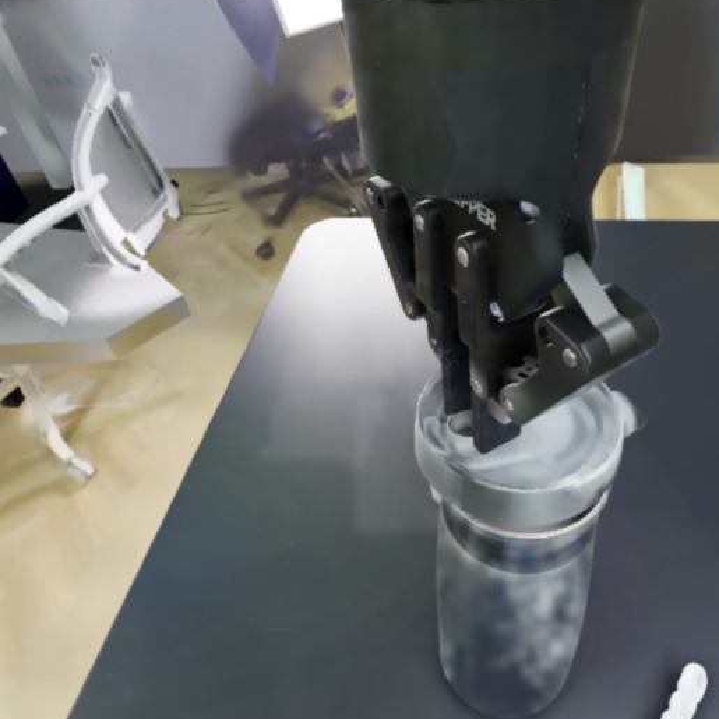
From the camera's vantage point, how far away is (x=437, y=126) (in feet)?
0.47

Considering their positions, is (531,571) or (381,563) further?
(381,563)

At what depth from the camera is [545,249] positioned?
160 mm

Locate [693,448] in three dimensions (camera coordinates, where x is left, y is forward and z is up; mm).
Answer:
(-311, 539, -83)

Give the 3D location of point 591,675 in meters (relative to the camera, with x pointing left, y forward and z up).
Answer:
(-0.166, 0.412, -0.226)

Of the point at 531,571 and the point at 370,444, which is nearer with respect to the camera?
the point at 531,571

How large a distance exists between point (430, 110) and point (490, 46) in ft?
0.06

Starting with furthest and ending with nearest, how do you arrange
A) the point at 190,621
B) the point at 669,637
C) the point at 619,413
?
1. the point at 190,621
2. the point at 669,637
3. the point at 619,413

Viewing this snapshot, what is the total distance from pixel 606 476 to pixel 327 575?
317mm

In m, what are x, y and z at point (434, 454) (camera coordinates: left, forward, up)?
(-0.032, 0.250, -0.040)

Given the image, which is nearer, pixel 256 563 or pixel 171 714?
pixel 171 714

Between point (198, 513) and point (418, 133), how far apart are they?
48.8 cm

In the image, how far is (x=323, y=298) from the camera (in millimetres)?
784

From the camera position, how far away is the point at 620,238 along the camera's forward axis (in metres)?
0.80

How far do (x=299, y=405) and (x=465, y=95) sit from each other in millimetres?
531

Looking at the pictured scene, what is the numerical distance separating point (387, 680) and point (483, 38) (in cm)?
42.8

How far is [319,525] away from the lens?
536 mm

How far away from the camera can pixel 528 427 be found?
0.27 meters

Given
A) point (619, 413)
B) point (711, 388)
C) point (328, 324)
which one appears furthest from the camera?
point (328, 324)

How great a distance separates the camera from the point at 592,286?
6.46 inches

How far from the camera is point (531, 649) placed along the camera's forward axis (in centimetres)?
32.3

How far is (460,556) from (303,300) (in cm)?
53.3

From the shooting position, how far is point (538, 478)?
9.70 inches
